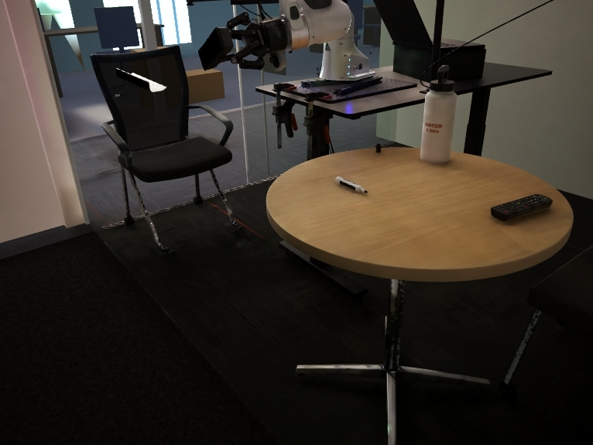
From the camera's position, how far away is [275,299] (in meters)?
2.048

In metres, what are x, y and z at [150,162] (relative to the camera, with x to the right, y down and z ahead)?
(-0.708, -0.289, 2.349)

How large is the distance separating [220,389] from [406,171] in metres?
0.928

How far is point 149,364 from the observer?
5.648 ft

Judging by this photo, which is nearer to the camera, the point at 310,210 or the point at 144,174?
the point at 310,210

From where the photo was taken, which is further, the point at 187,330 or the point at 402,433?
the point at 187,330

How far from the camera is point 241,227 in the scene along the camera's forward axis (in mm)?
2546

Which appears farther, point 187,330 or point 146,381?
point 187,330

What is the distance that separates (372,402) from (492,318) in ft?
2.171

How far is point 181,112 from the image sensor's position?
264.4cm

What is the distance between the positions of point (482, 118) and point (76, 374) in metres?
2.141

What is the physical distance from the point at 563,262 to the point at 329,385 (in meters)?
1.339

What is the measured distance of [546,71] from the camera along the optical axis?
7.140ft

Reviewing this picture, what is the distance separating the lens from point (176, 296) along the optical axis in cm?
209.0

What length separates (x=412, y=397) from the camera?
1549mm

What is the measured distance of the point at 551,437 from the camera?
1.400 meters

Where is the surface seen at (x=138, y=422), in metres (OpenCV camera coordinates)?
(-0.489, 0.617, 1.498)
